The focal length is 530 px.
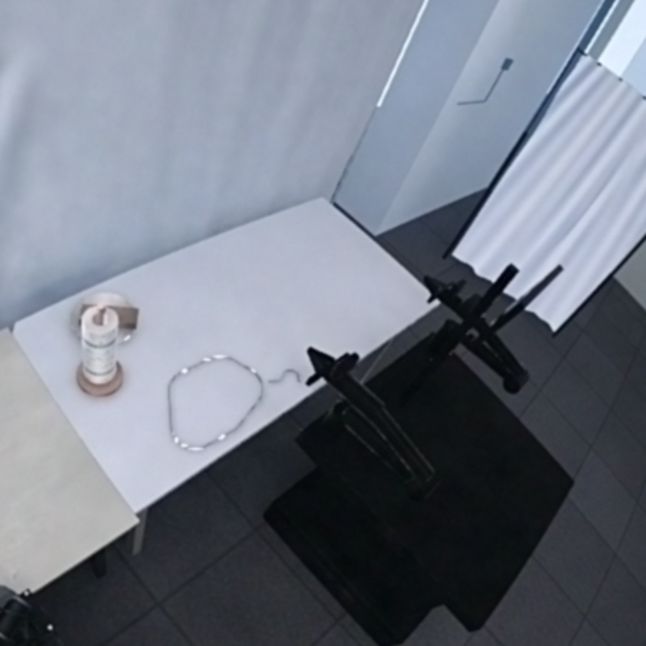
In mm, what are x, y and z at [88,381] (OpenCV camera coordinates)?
(-624, 146, 1313)

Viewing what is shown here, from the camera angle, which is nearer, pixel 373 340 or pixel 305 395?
pixel 305 395

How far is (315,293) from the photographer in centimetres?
185.3

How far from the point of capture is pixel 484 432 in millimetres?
1727

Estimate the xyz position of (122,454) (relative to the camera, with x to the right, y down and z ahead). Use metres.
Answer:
(-0.503, 0.326, 1.239)

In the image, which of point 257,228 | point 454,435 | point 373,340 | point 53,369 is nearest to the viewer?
point 53,369

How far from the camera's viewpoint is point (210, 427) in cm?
138.0

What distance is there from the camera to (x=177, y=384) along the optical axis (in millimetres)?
1429

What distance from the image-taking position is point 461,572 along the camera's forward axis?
1.360 meters

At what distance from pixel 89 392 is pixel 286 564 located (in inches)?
43.88

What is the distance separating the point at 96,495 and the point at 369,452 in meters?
0.775

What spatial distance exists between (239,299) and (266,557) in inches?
40.16

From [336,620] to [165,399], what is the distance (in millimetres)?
1174

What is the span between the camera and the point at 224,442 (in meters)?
1.364

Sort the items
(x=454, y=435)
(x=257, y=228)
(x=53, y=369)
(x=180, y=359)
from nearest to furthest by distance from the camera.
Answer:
(x=53, y=369) < (x=180, y=359) < (x=454, y=435) < (x=257, y=228)

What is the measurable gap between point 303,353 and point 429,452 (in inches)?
19.73

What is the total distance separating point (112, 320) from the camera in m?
1.200

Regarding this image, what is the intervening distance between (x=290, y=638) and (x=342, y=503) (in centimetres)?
61.1

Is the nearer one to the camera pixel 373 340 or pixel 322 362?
pixel 322 362

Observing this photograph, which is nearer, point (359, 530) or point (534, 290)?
point (534, 290)

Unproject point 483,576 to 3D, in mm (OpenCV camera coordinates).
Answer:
(483, 716, 1373)

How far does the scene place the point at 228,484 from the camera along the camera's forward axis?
2077 mm

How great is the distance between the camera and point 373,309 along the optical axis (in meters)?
1.907
